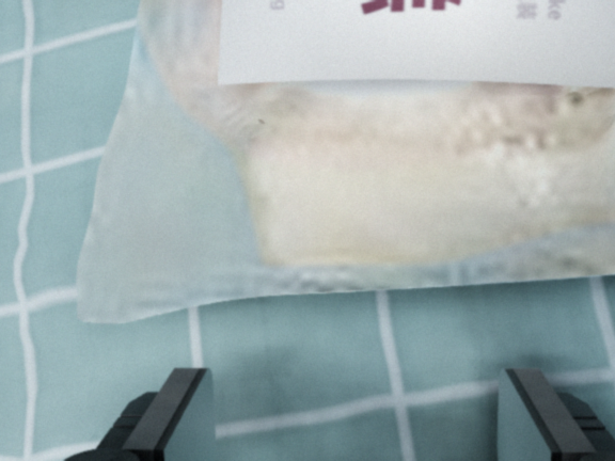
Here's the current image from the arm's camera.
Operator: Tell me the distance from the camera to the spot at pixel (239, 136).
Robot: 15.7cm.
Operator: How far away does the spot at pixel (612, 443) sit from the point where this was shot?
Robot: 12.1cm.
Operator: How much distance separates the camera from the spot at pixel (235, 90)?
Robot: 14.4cm.
